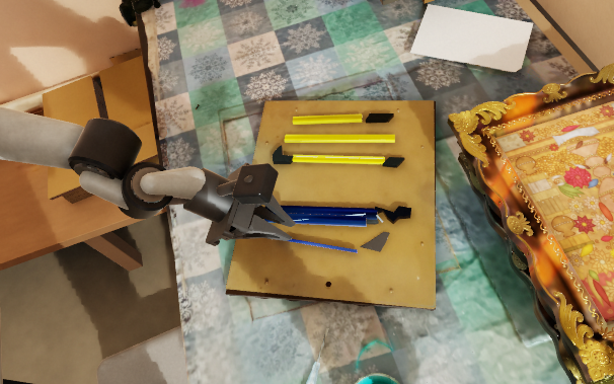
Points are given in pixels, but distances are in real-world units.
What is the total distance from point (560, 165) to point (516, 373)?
26.6 cm

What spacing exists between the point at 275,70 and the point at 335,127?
7.75 inches

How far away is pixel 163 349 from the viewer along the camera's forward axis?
118.5 cm

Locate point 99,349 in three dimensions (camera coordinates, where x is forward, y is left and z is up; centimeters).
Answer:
(140.6, 63.6, -48.2)

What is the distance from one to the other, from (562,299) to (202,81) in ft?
2.304

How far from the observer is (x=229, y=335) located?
0.642m

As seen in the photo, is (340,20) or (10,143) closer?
(10,143)

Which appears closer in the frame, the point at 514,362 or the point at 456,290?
the point at 514,362

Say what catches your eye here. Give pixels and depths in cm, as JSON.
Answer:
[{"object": "white card sheet", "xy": [509, 51], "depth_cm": 78.7}, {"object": "dark blue bar", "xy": [371, 211], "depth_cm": 66.3}, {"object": "long yellow bar", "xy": [279, 152], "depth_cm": 73.9}]

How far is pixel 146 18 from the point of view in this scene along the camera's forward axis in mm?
999

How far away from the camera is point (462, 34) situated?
2.692 ft

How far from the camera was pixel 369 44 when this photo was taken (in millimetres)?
863

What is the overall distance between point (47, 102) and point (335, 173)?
0.955 m

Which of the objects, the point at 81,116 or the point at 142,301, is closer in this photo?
the point at 81,116

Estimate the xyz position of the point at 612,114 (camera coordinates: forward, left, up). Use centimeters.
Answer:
(60.0, -40.5, 10.2)

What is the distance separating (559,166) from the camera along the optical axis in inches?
22.71

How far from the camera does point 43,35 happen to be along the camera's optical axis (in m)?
1.208

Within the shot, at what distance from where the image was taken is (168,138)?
82.9cm
